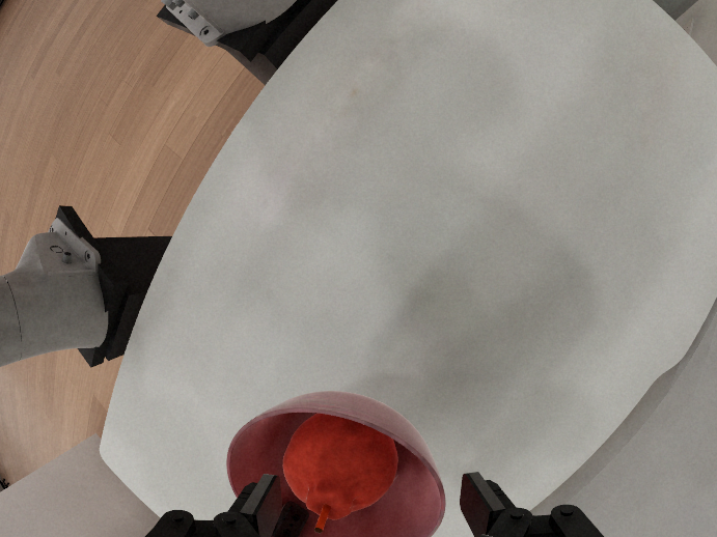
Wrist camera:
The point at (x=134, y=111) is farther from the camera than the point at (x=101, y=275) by 0.84m.
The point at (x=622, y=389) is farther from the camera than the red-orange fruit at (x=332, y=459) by 0.09m.
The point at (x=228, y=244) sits 0.34m from the camera.
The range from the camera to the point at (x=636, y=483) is 0.21m.
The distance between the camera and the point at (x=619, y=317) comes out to 0.27m.
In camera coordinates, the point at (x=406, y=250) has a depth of 0.31m.
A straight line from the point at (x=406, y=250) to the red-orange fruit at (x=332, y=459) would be 0.19m long.
